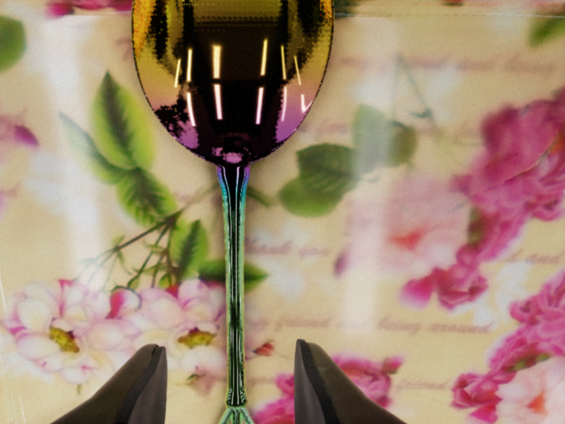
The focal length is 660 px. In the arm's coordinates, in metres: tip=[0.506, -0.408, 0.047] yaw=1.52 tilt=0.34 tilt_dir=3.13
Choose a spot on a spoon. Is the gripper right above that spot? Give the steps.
Spoon: pixel (225, 99)
Spot straight below the gripper: (228, 263)
Offset right in the image ≈ 0.000 m
Offset up in the image ≈ 0.043 m
Image right, in the arm's axes = (cos(yaw), sin(yaw)) = (cos(1.52), sin(1.52)) = (0.051, 0.999)
Image up, in the arm's axes = (-sin(yaw), cos(yaw)) = (-0.999, 0.051)
Move = offset right × image right + offset up × image up = 0.000 × (0.051, 0.999) + 0.043 × (-0.999, 0.051) = (-0.043, 0.002) m
Goal = tip + move = (0.506, -0.408) + (-0.043, 0.002) = (0.463, -0.406) m
Distance to move = √((-0.043)² + 0.002²) = 0.043 m
Lined up (within 0.02 m)? 0.043 ≥ 0.02, so no
